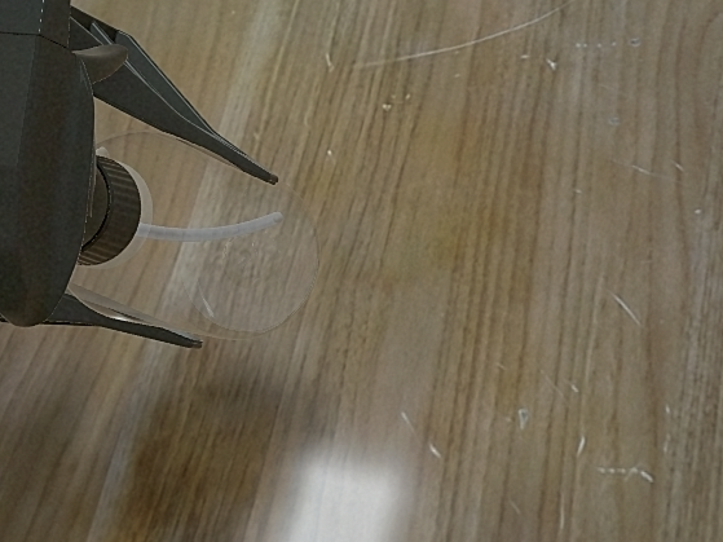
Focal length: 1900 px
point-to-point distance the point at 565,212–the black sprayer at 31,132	306 mm
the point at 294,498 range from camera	688 mm
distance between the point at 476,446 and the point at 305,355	76 mm
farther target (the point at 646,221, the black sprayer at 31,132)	the point at 646,221
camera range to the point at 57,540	681 mm
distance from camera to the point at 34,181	511 mm
